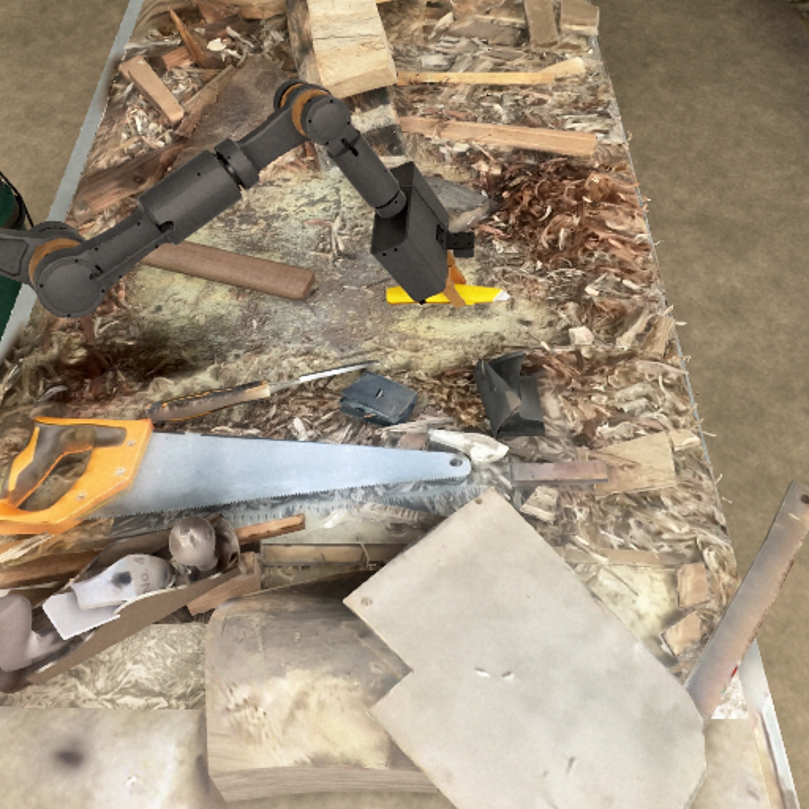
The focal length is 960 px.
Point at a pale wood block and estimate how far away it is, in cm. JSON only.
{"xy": [367, 59], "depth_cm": 136.7}
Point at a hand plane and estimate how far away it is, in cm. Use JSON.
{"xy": [90, 609], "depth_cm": 84.3}
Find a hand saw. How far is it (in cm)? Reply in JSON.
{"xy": [130, 471], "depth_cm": 100.5}
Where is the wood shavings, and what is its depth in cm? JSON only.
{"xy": [617, 411], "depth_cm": 108.9}
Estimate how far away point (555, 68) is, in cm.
153.6
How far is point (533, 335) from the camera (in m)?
1.182
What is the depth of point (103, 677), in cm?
89.2
